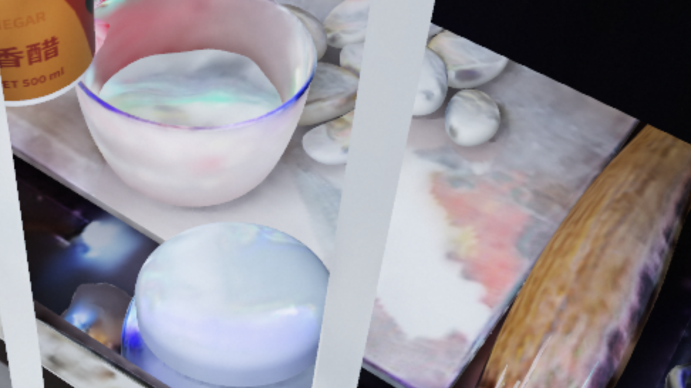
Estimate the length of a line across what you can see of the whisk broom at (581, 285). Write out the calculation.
True span ≈ 7.8 cm
Edges: (536, 263), (648, 319)
Span in pixels = √((648 - 536)² + (319 - 263)²) = 125 px
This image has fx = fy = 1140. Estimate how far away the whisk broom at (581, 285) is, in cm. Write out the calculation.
Depth = focal length × true span / span in pixels = 1140 × 7.8 / 125 = 71.1 cm
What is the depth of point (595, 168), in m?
0.837
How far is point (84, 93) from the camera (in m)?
0.717
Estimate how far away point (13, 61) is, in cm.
59.1
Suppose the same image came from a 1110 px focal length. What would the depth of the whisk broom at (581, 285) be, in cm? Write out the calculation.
Depth = focal length × true span / span in pixels = 1110 × 7.8 / 125 = 69.3 cm
